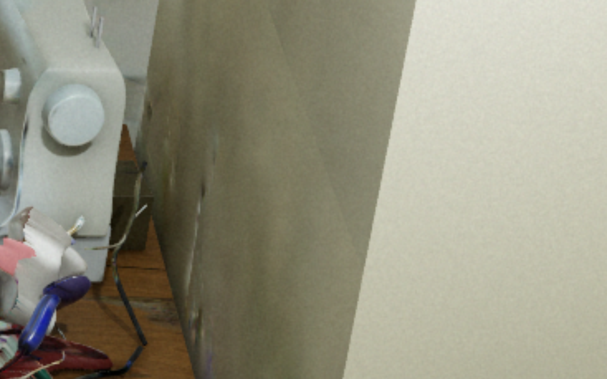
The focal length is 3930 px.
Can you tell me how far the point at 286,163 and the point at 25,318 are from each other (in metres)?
0.461

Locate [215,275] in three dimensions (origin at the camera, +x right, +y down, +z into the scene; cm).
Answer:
(-10.0, 9.8, 447.2)

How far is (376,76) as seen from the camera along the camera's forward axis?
3.770 meters

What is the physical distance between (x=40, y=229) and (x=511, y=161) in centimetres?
85.5

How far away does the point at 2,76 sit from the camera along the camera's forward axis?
178.18 inches

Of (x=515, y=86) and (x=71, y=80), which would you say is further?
(x=71, y=80)

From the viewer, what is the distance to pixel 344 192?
3863 millimetres

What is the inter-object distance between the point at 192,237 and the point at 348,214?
0.806 metres

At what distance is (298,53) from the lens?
4127mm

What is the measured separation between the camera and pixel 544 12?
3662 millimetres

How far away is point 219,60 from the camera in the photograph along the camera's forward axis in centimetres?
455.3

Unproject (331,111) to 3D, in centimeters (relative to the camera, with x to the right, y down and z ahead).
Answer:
(2.8, -7.8, 395.0)

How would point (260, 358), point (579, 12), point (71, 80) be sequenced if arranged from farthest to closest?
point (71, 80)
point (260, 358)
point (579, 12)

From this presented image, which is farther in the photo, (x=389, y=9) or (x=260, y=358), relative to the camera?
(x=260, y=358)

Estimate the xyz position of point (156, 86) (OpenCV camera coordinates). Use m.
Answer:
(-0.185, -0.129, 4.948)

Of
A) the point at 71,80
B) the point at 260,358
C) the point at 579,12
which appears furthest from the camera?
the point at 71,80

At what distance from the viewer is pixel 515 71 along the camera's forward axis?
368.6cm

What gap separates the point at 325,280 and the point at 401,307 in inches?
6.17

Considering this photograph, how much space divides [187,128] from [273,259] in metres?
0.575

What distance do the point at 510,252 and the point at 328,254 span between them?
223 millimetres

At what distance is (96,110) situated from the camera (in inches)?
176.85

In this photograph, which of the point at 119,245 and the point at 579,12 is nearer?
the point at 579,12

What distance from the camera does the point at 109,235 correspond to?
4.597 m
